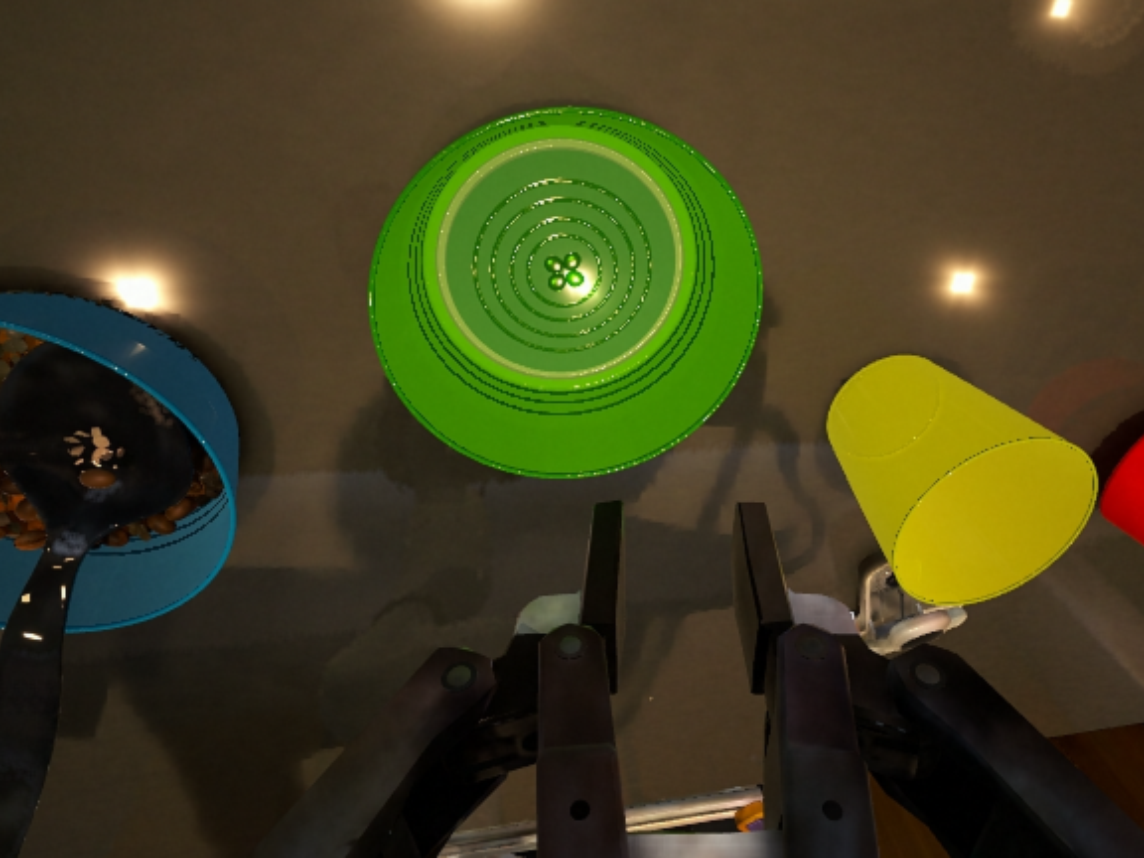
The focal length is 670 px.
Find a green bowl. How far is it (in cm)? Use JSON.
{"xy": [519, 247], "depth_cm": 23.2}
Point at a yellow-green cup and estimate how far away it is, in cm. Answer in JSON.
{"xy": [1021, 497], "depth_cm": 26.9}
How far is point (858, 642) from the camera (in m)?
0.12
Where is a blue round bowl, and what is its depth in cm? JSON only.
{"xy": [142, 569], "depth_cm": 24.9}
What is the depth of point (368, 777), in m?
0.10
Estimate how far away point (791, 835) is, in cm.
8.6
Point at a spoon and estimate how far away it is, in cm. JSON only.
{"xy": [34, 638], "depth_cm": 22.3}
